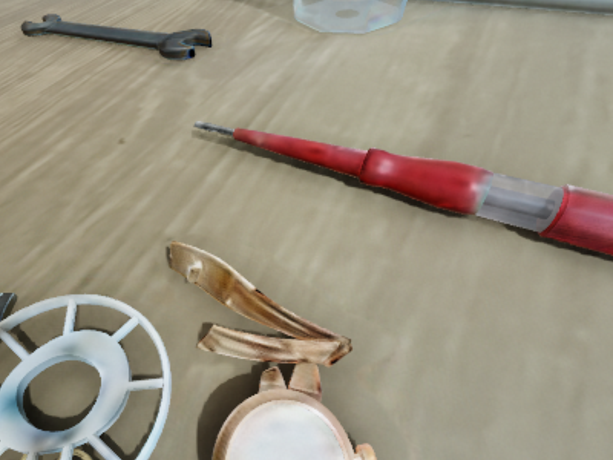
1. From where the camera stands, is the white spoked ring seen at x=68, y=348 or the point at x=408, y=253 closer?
white spoked ring seen at x=68, y=348
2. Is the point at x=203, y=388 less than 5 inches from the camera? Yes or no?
Yes.
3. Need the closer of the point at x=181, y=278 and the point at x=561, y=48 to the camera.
point at x=181, y=278
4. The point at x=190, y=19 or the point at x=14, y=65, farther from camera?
point at x=190, y=19
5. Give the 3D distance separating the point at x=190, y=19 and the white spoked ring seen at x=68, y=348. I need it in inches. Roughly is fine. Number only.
8
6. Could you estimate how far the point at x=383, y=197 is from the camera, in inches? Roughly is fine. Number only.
4
